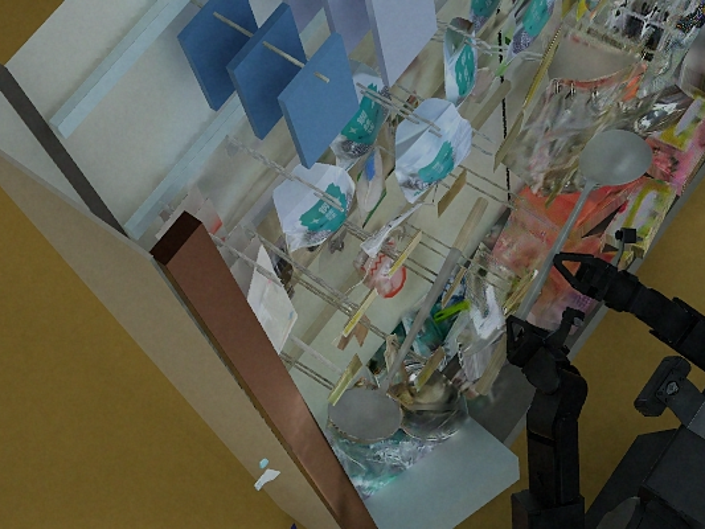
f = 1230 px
The straight-line distance between the spot at <568, 203> and the white teal packet @ <412, 172> is 1.49 meters.
As far as I can tell, the grey ladle @ <374, 423> is 2.09 meters from the camera.
The distance from the camera to the long-handled utensil @ <617, 155> comes out to 2.09 meters.
Looking through the camera, the white teal packet @ <412, 172> is about 1.77 meters away.
The spot at <242, 249> lies at roughly 1.72 meters from the camera.
Measured from the camera, the closer of the spot at <443, 275> and the spot at <331, 72> is the spot at <331, 72>.
The distance from the camera to the spot at <233, 249> comes out to 1.67 meters.
The estimated depth of the spot at <261, 78> from the camera is 1.53 meters.
